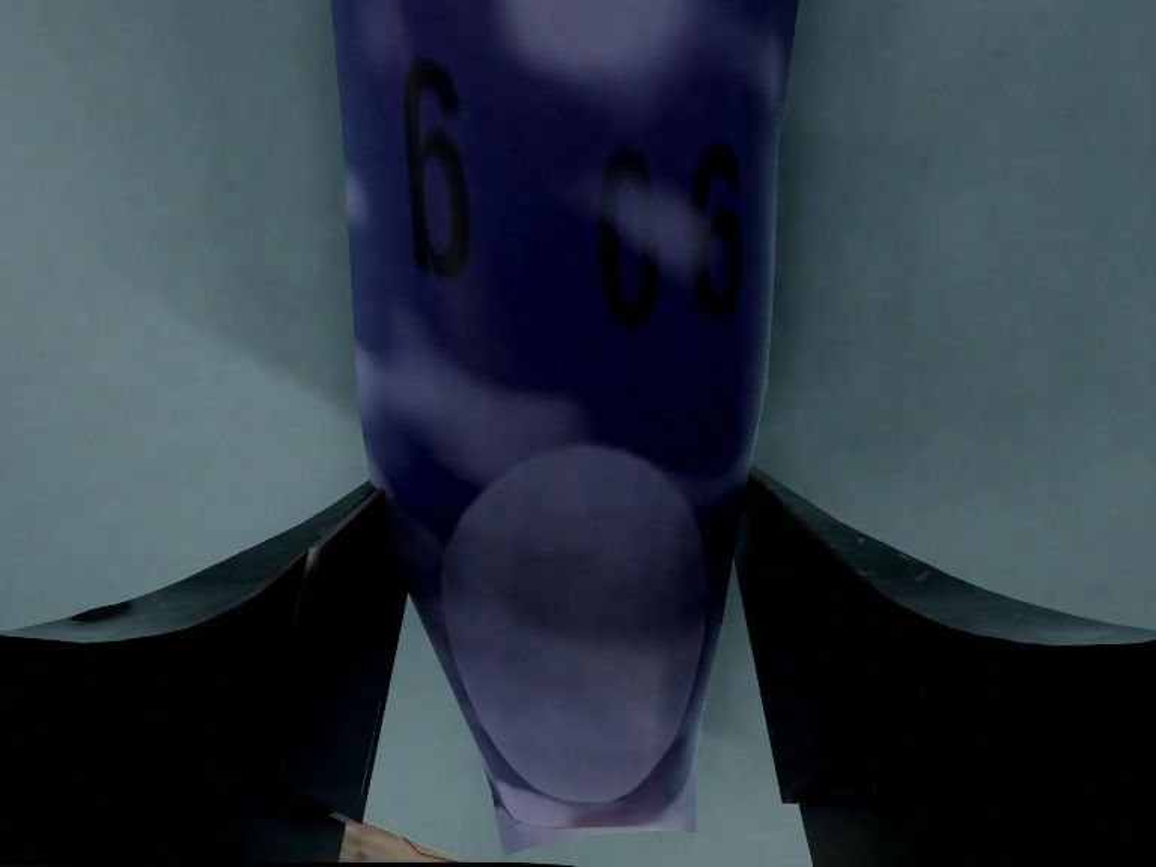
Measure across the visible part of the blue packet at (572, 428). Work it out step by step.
Actual span ≈ 6.8 cm
Edge pixels: (361, 428), (758, 428)
Span in the image = 758 - 361 = 397 px
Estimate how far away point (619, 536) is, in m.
0.113
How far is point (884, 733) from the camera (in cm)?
8.3
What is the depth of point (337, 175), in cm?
12.9
